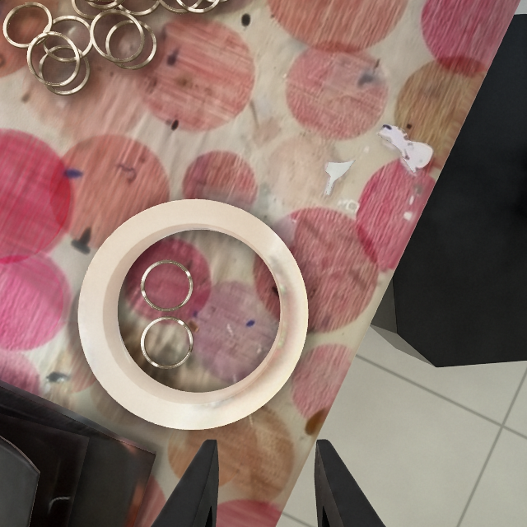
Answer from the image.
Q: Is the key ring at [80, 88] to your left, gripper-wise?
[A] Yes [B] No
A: [A]
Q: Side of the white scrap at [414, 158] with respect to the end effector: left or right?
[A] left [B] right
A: [B]
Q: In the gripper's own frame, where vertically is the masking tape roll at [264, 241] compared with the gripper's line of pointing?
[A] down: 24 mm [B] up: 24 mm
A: [B]
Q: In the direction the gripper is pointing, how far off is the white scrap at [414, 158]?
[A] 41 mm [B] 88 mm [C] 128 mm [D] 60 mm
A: [C]
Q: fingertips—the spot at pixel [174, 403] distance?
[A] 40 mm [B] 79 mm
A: [B]
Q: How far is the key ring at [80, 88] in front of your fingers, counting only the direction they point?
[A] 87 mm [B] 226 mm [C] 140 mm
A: [C]
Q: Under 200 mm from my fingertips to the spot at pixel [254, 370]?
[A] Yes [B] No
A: [A]
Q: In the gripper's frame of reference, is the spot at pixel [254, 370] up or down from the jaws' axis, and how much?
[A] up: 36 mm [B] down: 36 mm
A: [B]
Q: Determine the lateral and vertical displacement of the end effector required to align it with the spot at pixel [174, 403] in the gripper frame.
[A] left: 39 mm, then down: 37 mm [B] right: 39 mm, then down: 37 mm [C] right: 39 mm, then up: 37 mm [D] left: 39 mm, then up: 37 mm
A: [A]
